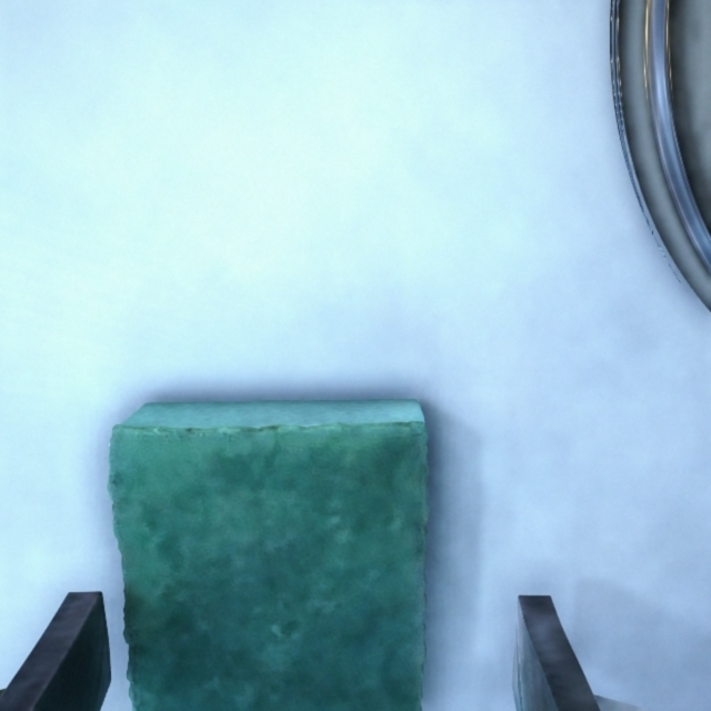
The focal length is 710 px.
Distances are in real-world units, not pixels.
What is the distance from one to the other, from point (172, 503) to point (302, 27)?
9.3cm

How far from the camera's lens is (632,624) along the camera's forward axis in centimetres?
16.6

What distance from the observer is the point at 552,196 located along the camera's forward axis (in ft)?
0.46

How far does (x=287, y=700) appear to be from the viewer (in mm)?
148

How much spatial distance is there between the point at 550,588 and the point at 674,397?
0.05 metres

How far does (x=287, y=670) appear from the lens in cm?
14.5

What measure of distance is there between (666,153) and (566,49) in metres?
0.03

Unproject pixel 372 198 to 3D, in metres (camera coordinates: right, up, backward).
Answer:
(0.003, 0.031, -0.139)

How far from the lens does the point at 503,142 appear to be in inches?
5.39

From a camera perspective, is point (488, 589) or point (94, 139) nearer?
point (94, 139)

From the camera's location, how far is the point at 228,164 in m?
0.14

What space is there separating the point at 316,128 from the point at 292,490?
0.07 metres

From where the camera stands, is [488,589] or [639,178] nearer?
[639,178]

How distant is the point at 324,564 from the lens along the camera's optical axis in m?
0.14

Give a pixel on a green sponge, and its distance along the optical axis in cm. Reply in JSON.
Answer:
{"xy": [320, 506], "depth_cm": 13.6}

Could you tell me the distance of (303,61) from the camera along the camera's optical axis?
13.2cm

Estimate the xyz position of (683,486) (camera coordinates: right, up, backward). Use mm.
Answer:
(73, -29, -157)
